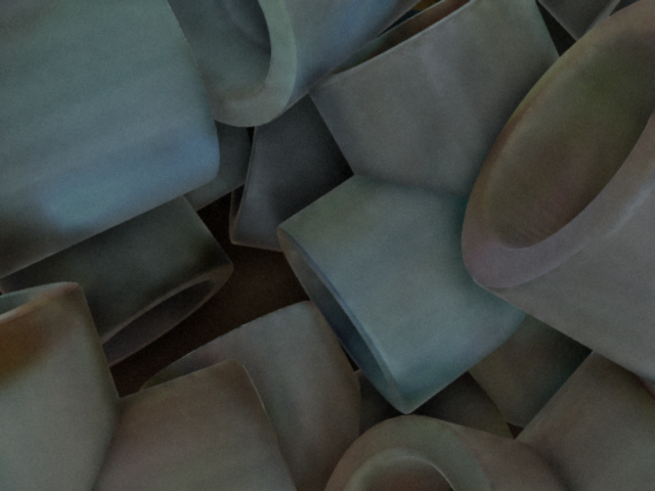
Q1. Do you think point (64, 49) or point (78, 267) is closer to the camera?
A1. Point (64, 49).

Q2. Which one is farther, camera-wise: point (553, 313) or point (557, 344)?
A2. Point (557, 344).

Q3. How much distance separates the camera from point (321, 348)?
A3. Approximately 4.1 inches.

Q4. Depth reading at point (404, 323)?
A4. Approximately 3.3 inches.

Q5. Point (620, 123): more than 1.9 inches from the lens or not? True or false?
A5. True.

